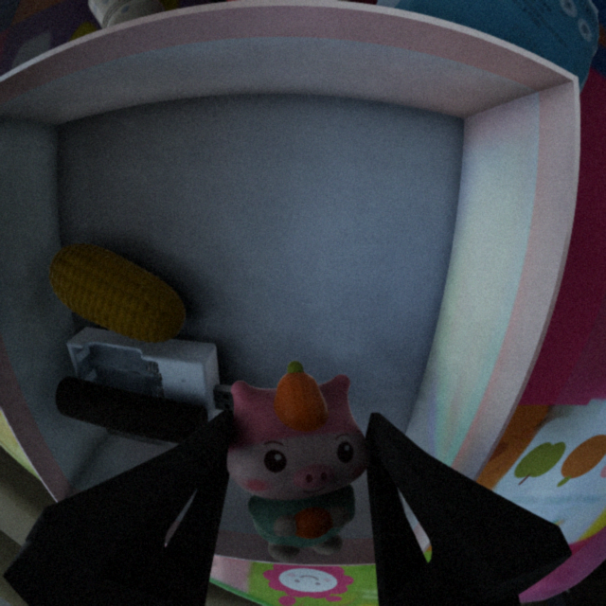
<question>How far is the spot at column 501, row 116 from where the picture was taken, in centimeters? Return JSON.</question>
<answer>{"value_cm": 7.5}</answer>
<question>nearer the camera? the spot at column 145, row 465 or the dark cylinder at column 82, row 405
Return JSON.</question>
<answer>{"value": "spot at column 145, row 465"}</answer>
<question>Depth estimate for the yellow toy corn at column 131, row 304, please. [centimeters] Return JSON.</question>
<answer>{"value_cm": 10.3}</answer>
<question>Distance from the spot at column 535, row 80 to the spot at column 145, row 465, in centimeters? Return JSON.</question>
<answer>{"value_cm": 13.3}</answer>
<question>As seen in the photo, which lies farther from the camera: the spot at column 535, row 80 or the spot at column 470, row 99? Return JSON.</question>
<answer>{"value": "spot at column 470, row 99"}</answer>
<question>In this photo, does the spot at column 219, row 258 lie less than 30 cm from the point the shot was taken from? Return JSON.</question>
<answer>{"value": true}</answer>
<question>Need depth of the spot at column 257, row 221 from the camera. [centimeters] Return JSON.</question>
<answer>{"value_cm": 11.9}</answer>
